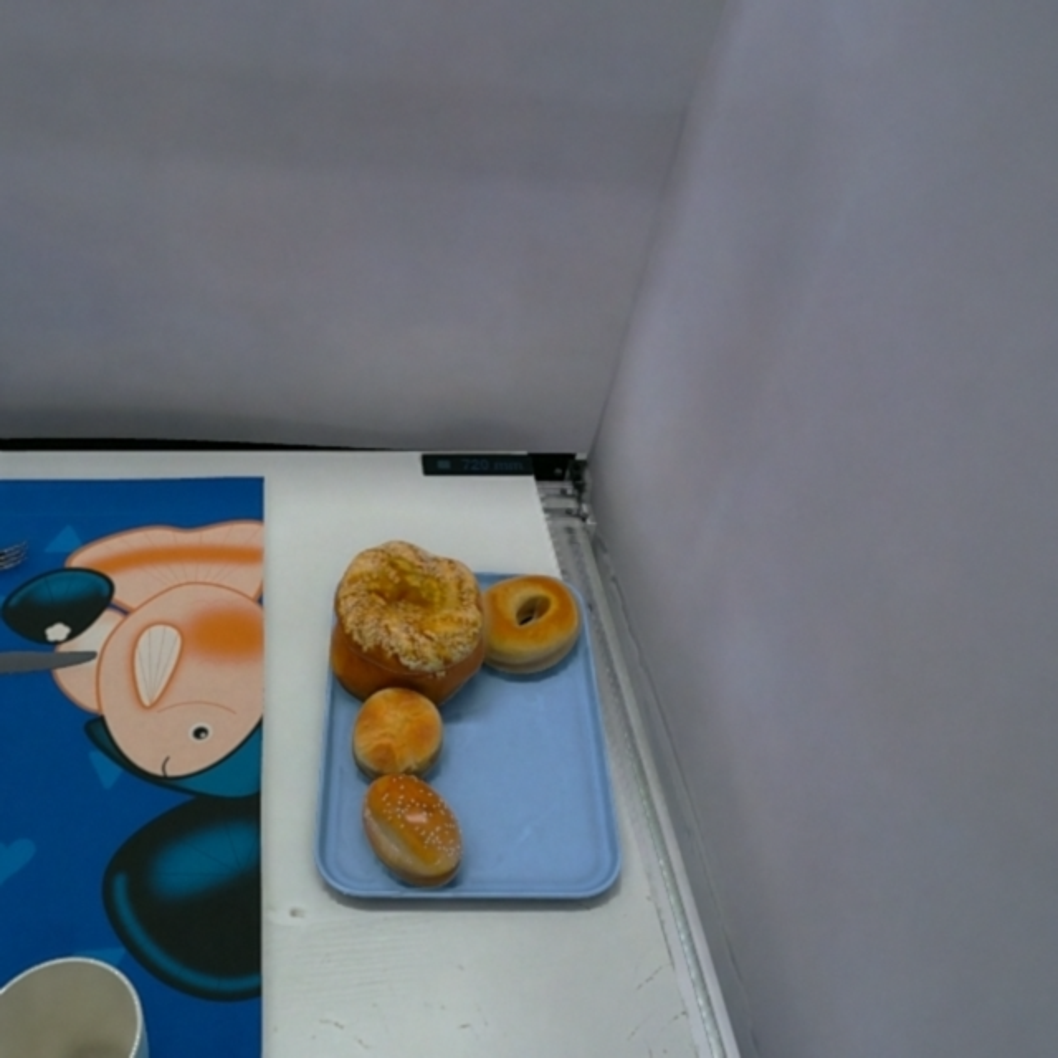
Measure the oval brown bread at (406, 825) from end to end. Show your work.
True size ≈ 8.8 cm
Opposite edges: (368, 787), (455, 874)
Size in the image = sqrt((455 - 368)^2 + (874 - 787)^2) = 123 px
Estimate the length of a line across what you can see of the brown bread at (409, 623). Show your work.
True size ≈ 11.3 cm
Opposite edges: (335, 620), (482, 626)
Size in the image = sqrt((482 - 335)^2 + (626 - 620)^2) = 147 px
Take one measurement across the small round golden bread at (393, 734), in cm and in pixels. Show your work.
True size ≈ 6.7 cm
Opposite edges: (352, 734), (442, 734)
Size in the image = 442 - 352 = 90 px
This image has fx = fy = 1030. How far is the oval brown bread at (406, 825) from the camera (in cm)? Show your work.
Depth = focal length * true size / size in the image = 1030 * 8.8 / 123 = 73.7 cm
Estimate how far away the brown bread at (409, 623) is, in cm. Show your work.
Depth = focal length * true size / size in the image = 1030 * 11.3 / 147 = 79.2 cm
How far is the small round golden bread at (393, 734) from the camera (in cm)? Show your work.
Depth = focal length * true size / size in the image = 1030 * 6.7 / 90 = 76.7 cm
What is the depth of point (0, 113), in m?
0.769
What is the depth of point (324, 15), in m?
0.758
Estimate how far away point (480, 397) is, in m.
1.034
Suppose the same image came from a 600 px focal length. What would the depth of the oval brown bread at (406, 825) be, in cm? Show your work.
Depth = focal length * true size / size in the image = 600 * 8.8 / 123 = 42.9 cm
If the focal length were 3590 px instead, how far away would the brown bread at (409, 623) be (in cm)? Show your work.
Depth = focal length * true size / size in the image = 3590 * 11.3 / 147 = 276.0 cm
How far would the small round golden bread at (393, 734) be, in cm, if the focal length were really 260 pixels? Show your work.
Depth = focal length * true size / size in the image = 260 * 6.7 / 90 = 19.4 cm
